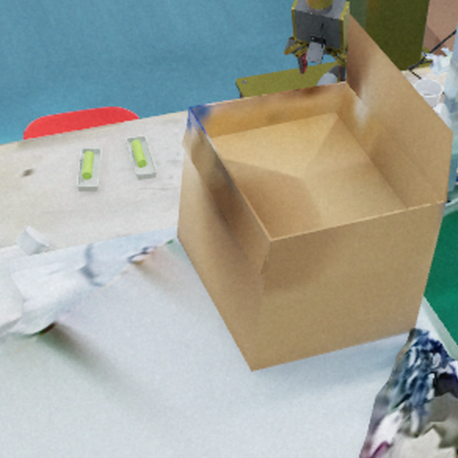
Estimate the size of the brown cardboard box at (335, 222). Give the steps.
True size ≈ 42.7 cm
Edges: (264, 94), (398, 335)
Size in pixels = sqrt((398 - 264)^2 + (335 - 94)^2) = 276 px
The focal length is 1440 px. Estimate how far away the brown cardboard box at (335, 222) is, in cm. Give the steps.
Distance = focal length * true size / size in pixels = 1440 * 42.7 / 276 = 222.8 cm
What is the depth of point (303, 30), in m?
2.499
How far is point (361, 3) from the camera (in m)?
3.075
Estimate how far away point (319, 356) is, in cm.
220.0
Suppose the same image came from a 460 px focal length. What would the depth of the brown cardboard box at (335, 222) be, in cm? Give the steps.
Distance = focal length * true size / size in pixels = 460 * 42.7 / 276 = 71.2 cm
